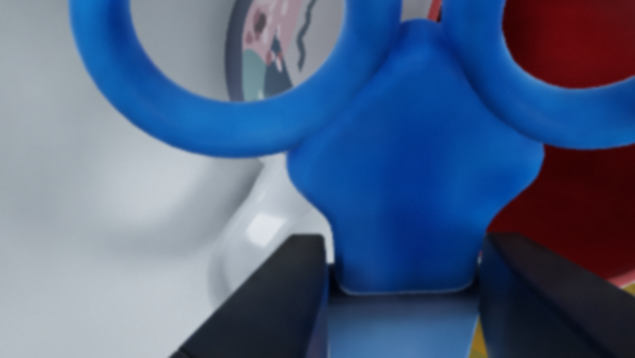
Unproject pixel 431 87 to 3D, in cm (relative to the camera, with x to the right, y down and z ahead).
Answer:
(1.1, -0.8, 8.2)

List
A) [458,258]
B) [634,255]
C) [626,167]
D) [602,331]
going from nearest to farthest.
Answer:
[602,331], [458,258], [634,255], [626,167]

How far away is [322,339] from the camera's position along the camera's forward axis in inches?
3.42

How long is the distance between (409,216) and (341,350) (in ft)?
0.089

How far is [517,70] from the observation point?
0.276ft

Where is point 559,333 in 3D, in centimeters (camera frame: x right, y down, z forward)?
(2.2, 1.4, 8.0)

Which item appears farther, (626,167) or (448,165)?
(626,167)

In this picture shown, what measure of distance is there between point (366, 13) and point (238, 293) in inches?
1.15

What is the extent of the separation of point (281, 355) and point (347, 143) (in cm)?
2.4

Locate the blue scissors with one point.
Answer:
(407, 220)

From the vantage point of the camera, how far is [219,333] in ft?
0.248

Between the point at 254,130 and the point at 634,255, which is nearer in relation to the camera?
the point at 254,130

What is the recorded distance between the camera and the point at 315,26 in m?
0.178

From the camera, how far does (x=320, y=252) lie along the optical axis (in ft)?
0.317

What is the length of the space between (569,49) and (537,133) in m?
0.146

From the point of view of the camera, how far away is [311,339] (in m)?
0.076

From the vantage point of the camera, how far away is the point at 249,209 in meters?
0.220

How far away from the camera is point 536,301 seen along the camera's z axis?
3.35 inches
